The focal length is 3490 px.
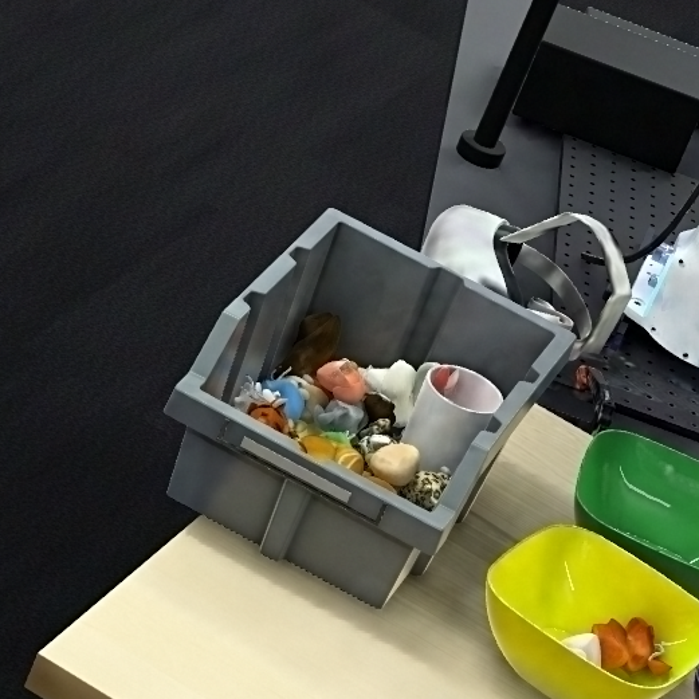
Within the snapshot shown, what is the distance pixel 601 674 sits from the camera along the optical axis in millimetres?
3011

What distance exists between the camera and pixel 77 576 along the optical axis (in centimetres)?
458.4

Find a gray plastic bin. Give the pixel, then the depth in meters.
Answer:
(443,306), 3.347 meters

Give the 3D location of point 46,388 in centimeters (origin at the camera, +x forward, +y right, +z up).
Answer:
(494.5, -42.9, -5.5)

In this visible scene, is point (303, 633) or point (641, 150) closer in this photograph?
point (303, 633)

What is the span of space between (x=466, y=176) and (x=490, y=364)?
681mm

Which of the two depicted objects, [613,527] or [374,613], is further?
[613,527]

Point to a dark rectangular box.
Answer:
(654, 93)

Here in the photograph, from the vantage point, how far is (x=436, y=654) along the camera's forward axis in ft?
10.149

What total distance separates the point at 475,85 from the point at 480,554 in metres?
1.075

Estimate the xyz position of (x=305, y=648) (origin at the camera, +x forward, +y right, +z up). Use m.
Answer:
(3.026, -0.038, -0.259)

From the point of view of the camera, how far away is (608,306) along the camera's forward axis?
11.843ft

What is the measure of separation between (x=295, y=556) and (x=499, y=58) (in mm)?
1318

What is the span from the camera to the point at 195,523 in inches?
123.12

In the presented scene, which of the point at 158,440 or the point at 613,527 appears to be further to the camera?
the point at 158,440

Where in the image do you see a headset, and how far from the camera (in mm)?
[480,256], 3627 mm

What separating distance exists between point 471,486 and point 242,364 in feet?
0.870

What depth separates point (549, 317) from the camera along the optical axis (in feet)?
11.793

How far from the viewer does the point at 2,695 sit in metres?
4.311

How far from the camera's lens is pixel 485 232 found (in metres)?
3.674
